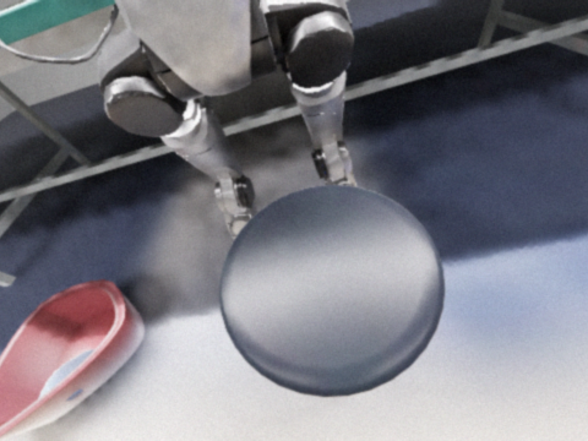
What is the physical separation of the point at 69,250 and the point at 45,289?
0.681ft

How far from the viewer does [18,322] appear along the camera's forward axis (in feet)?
3.154

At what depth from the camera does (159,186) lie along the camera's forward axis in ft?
4.381

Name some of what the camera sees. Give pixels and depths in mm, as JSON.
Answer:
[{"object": "round stool", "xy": [330, 298], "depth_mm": 317}, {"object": "red basin", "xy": [69, 339], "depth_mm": 846}]

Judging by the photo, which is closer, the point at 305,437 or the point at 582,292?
the point at 305,437

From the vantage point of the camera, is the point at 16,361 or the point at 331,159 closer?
the point at 331,159

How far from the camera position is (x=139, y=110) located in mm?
289

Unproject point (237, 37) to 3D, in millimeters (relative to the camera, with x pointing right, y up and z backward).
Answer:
(-56, 178, -228)

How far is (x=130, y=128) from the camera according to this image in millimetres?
314

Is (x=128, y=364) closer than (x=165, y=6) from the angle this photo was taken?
No

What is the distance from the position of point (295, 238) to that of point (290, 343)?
0.517ft

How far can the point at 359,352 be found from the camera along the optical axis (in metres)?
0.274

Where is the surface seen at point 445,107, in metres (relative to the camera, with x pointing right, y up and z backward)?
(0.749, 0.562, -1.172)

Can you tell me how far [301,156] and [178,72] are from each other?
98.2 cm

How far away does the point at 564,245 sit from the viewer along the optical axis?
0.669 metres

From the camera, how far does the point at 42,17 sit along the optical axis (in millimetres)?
311

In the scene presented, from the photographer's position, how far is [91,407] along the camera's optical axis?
695 millimetres

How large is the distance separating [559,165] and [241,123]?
122.3cm
